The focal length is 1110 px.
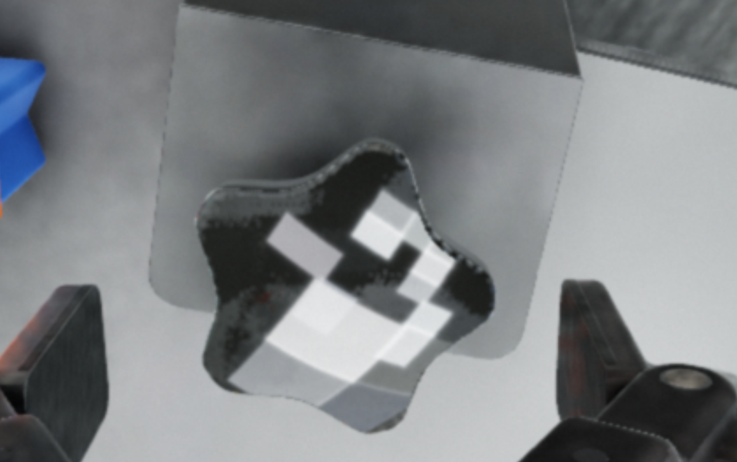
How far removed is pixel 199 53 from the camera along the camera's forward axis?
21.1 centimetres

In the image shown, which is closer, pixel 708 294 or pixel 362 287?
pixel 362 287

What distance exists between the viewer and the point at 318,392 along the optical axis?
18.7cm

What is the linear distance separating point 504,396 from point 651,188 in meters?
0.066

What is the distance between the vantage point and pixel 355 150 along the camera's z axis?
0.178 m

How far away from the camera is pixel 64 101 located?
26.9 cm

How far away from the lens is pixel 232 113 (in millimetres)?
214

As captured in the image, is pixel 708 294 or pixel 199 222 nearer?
pixel 199 222

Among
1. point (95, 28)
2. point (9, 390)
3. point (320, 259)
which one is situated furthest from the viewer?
point (95, 28)

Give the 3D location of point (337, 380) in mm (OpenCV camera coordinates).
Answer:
(-5, 25, 186)

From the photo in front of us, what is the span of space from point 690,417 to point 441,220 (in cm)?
10.7

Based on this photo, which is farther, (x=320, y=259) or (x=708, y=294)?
(x=708, y=294)

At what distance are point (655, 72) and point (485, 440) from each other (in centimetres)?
10.5

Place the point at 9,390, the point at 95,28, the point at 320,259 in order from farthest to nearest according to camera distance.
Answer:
the point at 95,28 > the point at 320,259 > the point at 9,390

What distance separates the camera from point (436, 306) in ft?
0.596

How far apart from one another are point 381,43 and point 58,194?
0.107m

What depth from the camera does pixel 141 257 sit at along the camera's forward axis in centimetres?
28.1

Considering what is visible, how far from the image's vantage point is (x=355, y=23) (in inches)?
8.49

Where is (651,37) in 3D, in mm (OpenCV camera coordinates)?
(274, -187, 1072)

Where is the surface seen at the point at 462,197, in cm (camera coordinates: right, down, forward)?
(1.9, -0.7, 21.8)

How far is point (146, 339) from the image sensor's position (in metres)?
0.288

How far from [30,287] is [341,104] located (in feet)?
0.376

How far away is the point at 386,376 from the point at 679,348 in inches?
4.93
